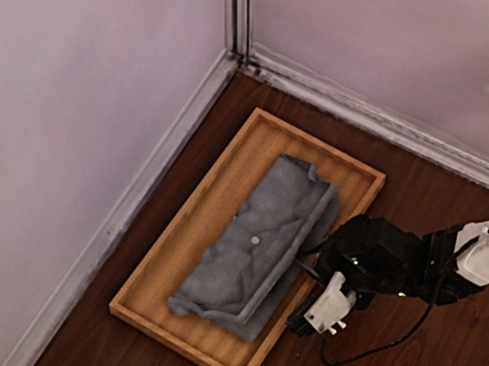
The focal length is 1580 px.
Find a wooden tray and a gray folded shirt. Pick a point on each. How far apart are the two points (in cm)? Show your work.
Wooden tray: pixel (180, 216), depth: about 217.1 cm
Gray folded shirt: pixel (232, 282), depth: about 211.5 cm
Offset in the image plane: about 11.3 cm
Depth offset = 217.1 - 211.5 = 5.6 cm
Total distance = sqrt(offset in the image plane^2 + depth offset^2) = sqrt(11.3^2 + 5.6^2) = 12.6 cm
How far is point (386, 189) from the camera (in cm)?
221.1
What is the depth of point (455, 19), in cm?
206.1
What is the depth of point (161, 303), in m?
2.127
